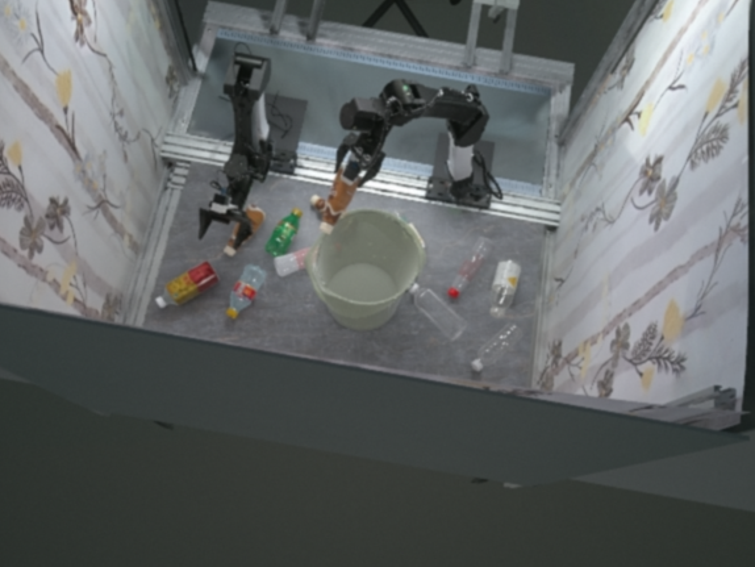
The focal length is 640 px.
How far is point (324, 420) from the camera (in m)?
1.296
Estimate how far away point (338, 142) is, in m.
2.024
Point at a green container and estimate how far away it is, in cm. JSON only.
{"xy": [382, 251], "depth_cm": 182.1}
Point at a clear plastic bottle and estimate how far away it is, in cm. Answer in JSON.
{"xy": [436, 305], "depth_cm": 181.9}
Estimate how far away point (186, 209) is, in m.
1.938
